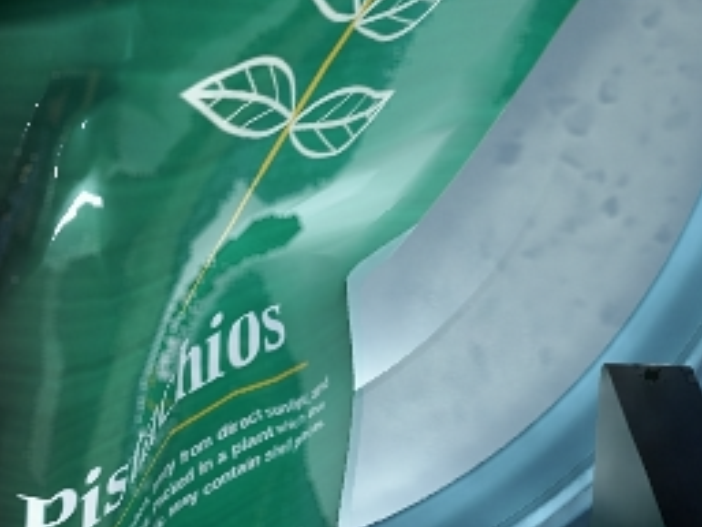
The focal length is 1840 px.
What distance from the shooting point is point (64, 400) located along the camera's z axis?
0.653 feet

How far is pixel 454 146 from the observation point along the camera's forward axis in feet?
0.794

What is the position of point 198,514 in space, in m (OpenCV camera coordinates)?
(-0.020, 0.033, 0.243)

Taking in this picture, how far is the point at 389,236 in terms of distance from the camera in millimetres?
255

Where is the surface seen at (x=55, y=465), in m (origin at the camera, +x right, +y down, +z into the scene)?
(-0.033, 0.023, 0.204)

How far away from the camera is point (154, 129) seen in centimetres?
18.5

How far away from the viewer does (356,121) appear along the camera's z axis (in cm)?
21.2

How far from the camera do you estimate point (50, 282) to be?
0.188 metres

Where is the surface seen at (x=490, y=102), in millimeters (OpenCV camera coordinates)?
(18, -21, 239)

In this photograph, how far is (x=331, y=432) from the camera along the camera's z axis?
10.28 inches

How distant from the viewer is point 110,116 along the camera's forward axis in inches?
7.15

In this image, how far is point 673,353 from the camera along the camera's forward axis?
0.831 ft
